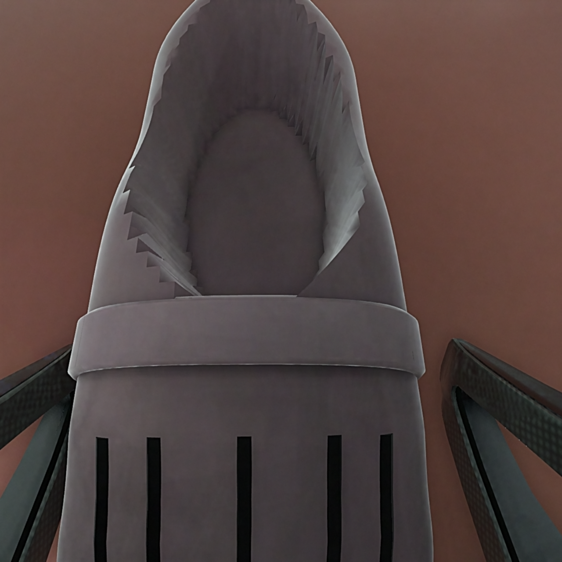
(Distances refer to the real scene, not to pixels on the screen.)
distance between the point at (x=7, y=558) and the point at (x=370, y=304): 87 mm
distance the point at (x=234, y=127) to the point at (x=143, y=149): 51 mm
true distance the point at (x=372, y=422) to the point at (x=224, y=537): 33 mm
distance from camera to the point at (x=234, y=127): 133 mm
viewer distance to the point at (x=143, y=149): 90 mm
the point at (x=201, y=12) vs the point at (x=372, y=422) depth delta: 33 mm
